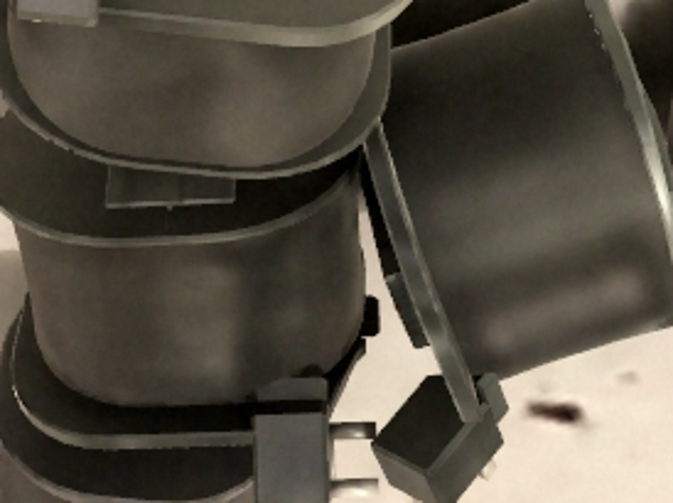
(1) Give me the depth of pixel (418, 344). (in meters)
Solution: 0.144 m.
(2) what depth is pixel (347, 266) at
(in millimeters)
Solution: 145 mm.
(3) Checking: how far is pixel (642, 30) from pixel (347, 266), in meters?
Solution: 0.035 m.
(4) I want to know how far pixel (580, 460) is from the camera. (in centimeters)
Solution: 20.1 cm.
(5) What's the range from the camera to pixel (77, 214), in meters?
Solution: 0.136 m.
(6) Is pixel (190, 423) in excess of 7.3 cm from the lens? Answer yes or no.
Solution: Yes.
